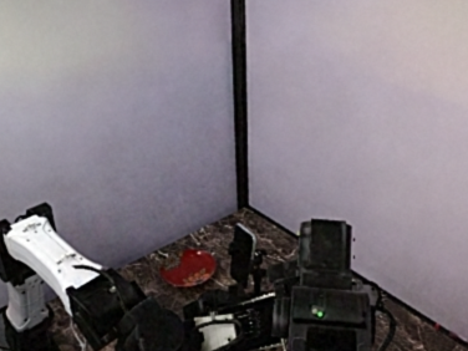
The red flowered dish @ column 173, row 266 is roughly 0.155 m across.
